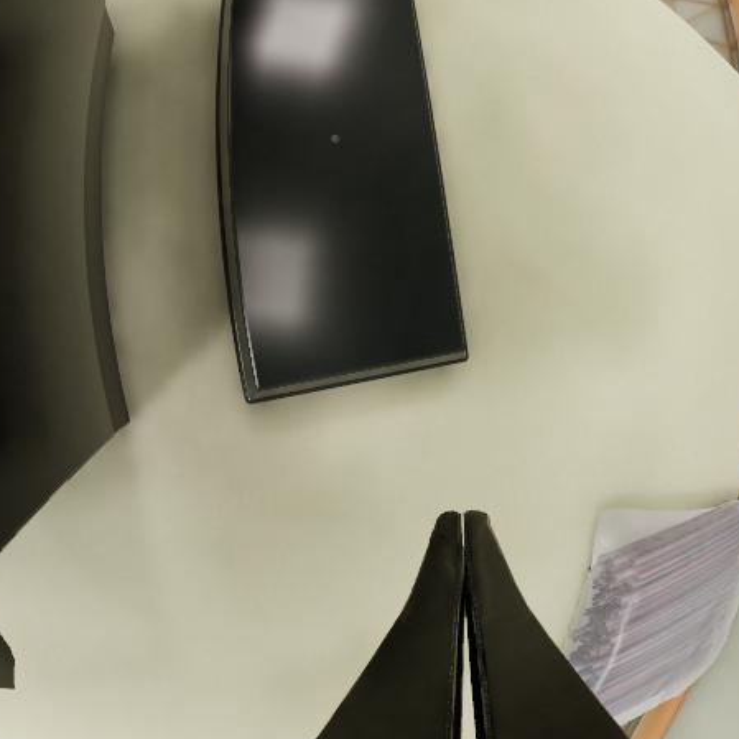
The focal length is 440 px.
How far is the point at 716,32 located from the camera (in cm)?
38.8

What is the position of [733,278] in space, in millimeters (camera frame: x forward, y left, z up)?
(303, -337, 86)

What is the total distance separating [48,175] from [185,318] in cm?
9.9

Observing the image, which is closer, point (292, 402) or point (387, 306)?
point (387, 306)

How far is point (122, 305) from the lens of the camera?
0.645 ft

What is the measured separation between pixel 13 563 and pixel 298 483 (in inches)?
7.54

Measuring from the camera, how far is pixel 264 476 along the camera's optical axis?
22.0 centimetres

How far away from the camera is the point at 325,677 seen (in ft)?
0.771

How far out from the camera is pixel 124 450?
0.202 metres

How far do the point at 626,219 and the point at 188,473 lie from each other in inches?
12.79

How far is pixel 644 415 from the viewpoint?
280 mm

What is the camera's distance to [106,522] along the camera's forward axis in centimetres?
20.0

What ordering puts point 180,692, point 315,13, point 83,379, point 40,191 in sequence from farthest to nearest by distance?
point 180,692
point 315,13
point 83,379
point 40,191

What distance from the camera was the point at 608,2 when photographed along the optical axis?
0.820 ft

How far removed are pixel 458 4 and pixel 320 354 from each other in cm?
25.4

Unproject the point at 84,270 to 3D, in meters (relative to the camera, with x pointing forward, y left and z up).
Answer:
(0.163, 0.127, 0.041)

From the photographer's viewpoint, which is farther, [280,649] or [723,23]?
[723,23]
